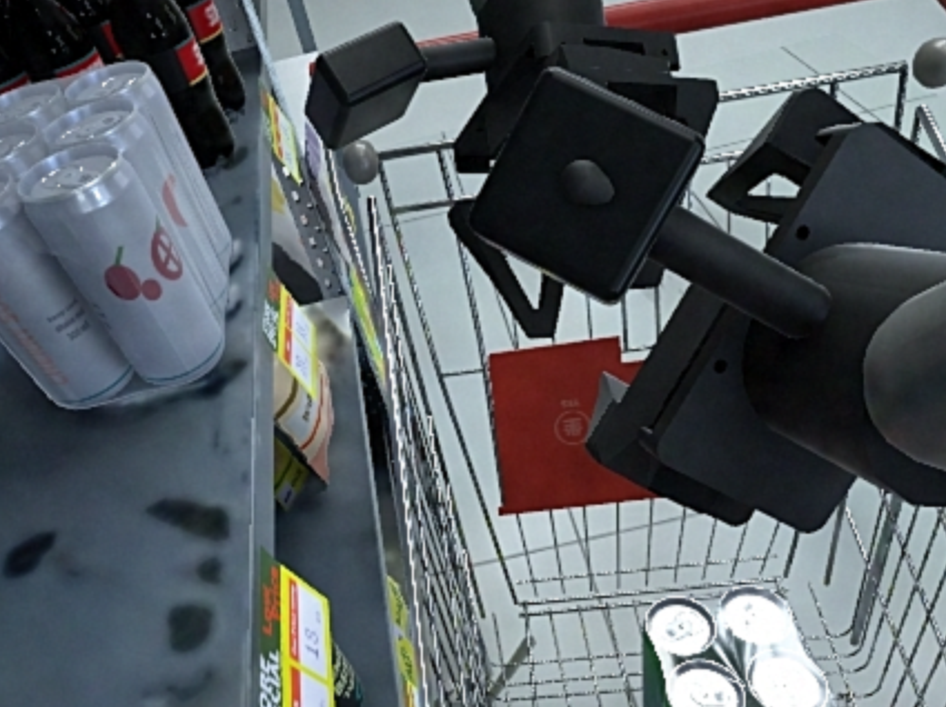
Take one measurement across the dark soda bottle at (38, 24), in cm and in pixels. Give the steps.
Real size: about 5.0 cm
Edge pixels: (11, 39), (66, 9)
Apparent size = sqrt((66 - 11)^2 + (39 - 9)^2) = 63 px
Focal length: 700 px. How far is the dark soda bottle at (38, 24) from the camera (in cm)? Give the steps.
Depth = focal length * real size / apparent size = 700 * 5.0 / 63 = 55.6 cm
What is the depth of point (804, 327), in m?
0.166
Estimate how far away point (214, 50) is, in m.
0.660
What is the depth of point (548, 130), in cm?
16.1
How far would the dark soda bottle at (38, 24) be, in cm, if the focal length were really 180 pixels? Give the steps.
Depth = focal length * real size / apparent size = 180 * 5.0 / 63 = 14.3 cm
